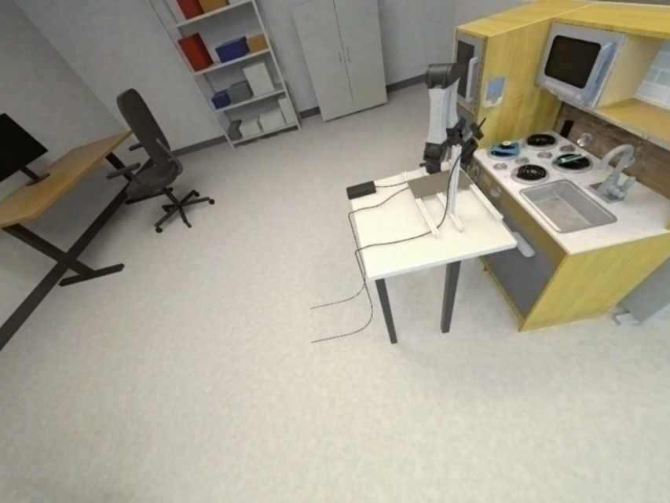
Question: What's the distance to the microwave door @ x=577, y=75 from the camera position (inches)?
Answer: 32.9

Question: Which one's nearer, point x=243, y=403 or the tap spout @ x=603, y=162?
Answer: tap spout @ x=603, y=162

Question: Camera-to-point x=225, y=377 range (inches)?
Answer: 57.1

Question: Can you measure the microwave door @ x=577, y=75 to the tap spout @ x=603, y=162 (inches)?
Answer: 13.3

